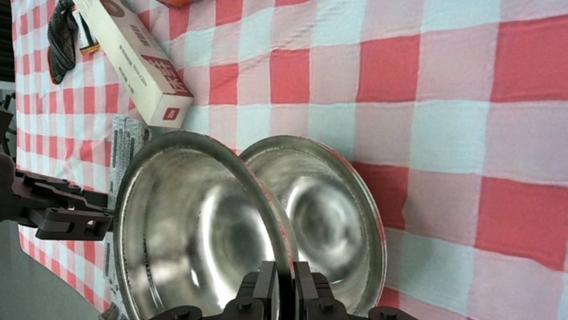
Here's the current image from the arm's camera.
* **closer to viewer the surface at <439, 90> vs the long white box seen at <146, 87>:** the surface at <439, 90>
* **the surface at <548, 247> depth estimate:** 16.8 cm
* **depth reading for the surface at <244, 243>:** 20.3 cm
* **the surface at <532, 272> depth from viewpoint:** 17.2 cm
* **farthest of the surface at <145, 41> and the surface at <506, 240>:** the surface at <145, 41>
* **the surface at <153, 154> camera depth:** 18.1 cm
